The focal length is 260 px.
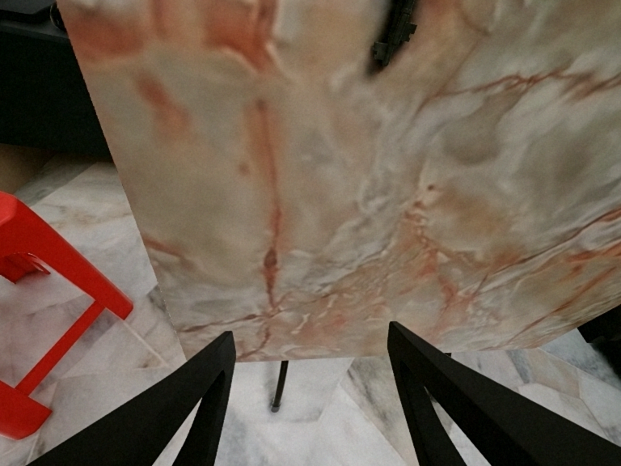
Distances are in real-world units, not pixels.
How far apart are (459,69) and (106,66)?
25.2 centimetres

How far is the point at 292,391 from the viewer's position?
0.746 m

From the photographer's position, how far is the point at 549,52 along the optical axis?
199mm

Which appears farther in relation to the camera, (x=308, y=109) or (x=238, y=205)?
(x=238, y=205)

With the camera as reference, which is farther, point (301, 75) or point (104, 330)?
point (104, 330)

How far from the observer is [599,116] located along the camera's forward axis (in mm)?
242

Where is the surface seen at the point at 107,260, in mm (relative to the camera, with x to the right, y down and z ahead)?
(-694, 96, 895)

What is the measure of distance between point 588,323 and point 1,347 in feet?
6.490

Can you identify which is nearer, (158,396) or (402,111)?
(158,396)

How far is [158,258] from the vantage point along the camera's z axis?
1.005 ft

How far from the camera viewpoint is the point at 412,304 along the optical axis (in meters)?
0.459

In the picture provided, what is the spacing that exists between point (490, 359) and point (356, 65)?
1.119 metres

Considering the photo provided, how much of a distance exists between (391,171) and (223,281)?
9.93 inches

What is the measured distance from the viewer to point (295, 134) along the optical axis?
221 mm

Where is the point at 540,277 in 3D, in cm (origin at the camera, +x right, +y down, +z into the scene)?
(38.7, 7.4, 44.0)

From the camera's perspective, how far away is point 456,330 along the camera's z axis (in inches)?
22.15

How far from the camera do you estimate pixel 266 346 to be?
51.1 cm

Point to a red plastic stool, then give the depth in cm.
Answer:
[18, 220], 46.0 cm
